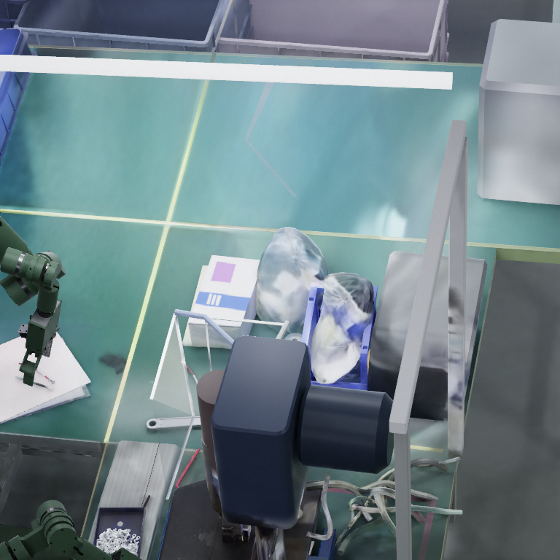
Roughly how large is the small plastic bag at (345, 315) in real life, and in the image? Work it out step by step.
Physical size ≈ 17.0 cm
Edge pixels: (343, 346), (349, 273)
Apparent size = sqrt((349 - 343)^2 + (346 - 273)^2) = 73 px
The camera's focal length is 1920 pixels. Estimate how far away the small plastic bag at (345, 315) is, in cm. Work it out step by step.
Distance = focal length * physical size / apparent size = 1920 * 17.0 / 73 = 447.1 cm
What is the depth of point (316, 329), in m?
4.38
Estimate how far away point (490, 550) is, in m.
5.03
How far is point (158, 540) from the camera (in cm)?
410.4
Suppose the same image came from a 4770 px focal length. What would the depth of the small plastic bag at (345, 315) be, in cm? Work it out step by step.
Distance = focal length * physical size / apparent size = 4770 * 17.0 / 73 = 1110.8 cm
